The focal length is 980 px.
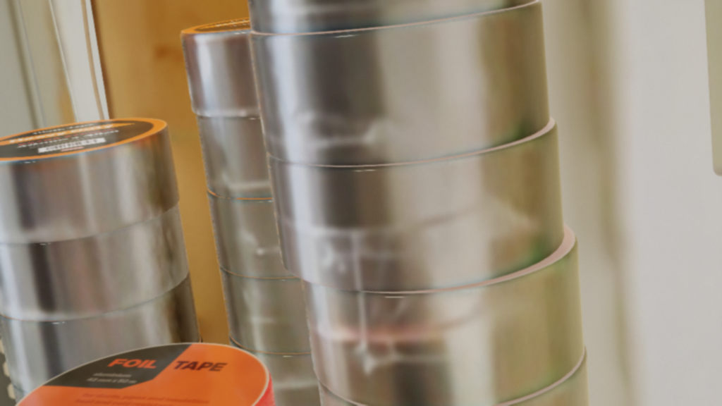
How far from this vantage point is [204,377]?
1.603 ft

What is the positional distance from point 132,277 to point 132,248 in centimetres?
1.8

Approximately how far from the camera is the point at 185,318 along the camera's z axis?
0.649m

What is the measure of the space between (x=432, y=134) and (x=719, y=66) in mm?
110

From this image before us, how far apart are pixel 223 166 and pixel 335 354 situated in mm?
221

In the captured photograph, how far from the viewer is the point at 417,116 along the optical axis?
38.5cm

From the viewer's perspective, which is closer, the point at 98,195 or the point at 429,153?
the point at 429,153

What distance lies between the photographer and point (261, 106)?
43.0 centimetres

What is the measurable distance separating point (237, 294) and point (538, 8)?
0.312 m

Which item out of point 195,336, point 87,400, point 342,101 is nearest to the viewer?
point 342,101

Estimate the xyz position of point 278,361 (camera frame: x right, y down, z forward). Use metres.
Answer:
(-0.054, 0.103, 0.638)

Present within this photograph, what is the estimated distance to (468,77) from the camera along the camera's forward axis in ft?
1.264

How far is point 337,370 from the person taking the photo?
0.433 m

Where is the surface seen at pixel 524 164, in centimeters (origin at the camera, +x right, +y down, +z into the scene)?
(6.7, -1.6, 40.3)

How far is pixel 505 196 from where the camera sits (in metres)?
0.399

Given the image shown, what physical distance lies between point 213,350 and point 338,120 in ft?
0.602

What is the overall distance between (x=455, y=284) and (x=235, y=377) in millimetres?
141

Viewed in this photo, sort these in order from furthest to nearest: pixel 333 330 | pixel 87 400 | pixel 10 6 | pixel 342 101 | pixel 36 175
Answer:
pixel 10 6, pixel 36 175, pixel 87 400, pixel 333 330, pixel 342 101

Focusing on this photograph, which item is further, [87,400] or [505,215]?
[87,400]

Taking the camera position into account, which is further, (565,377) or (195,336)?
(195,336)

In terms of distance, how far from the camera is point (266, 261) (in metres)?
0.620

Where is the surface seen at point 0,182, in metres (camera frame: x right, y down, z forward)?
(-0.214, -0.012, 0.581)

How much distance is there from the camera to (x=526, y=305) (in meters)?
0.408
